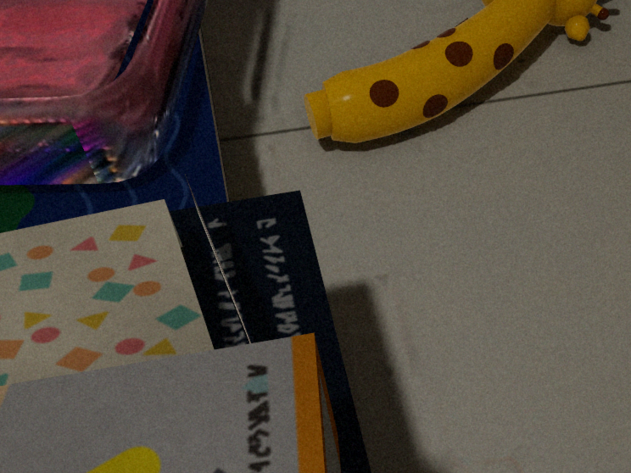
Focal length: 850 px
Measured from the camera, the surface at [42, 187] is 41.3 cm away.
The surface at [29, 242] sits 30.7 cm from the camera.
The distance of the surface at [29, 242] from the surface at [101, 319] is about 5.0 cm.
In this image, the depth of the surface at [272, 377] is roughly 22.1 cm.
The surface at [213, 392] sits 22.1 cm from the camera.
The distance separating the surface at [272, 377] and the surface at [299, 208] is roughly 12.7 cm.
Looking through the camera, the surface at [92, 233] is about 30.5 cm away.
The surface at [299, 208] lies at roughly 33.8 cm from the camera.
